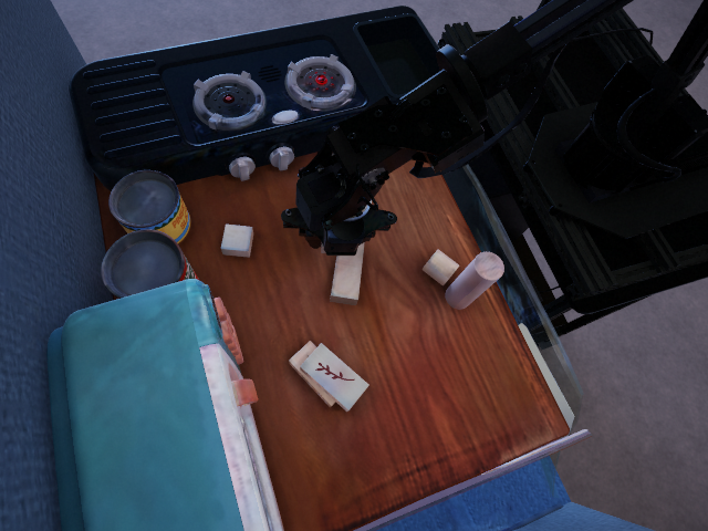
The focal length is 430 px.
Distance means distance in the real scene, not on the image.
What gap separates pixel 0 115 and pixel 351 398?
0.36 m

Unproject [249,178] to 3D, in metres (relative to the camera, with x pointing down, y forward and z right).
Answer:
(-0.104, 0.512, -0.125)

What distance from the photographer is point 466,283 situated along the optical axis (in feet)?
1.41

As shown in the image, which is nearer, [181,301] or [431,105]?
[431,105]

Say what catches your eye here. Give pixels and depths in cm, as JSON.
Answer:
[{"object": "white square block", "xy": [237, 243], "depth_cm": 46.4}, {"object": "yellow pineapple can", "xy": [136, 206], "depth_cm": 43.2}, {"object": "white rectangular block", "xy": [319, 368], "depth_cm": 40.7}]

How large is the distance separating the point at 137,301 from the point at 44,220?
0.380ft

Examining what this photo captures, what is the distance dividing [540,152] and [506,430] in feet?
1.16

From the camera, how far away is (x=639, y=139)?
1.551ft

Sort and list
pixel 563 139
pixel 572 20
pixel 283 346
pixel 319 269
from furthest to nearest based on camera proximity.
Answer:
pixel 563 139 > pixel 319 269 > pixel 283 346 > pixel 572 20

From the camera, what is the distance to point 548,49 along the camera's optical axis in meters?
0.25

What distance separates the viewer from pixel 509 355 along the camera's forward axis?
46.6 cm

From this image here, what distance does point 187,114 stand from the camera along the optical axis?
494 millimetres

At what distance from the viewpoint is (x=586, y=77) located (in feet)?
2.36

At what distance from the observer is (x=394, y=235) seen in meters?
0.51

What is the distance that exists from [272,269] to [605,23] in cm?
70.1

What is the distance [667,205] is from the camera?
0.55 m

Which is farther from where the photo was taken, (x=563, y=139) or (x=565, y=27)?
(x=563, y=139)

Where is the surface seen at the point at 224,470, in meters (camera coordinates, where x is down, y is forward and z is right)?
(0.122, 0.255, -0.077)
